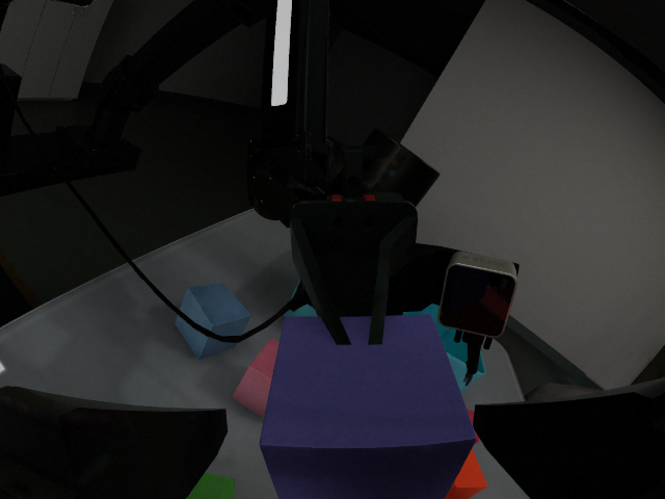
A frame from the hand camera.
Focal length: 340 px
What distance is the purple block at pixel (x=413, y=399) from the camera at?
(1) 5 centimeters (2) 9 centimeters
2
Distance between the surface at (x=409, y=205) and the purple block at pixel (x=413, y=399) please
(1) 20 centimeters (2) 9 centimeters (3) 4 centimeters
2
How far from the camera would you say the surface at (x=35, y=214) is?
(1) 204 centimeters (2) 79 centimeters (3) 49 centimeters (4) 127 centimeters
4
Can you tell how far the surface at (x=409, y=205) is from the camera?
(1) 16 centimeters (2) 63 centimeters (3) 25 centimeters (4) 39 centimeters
1
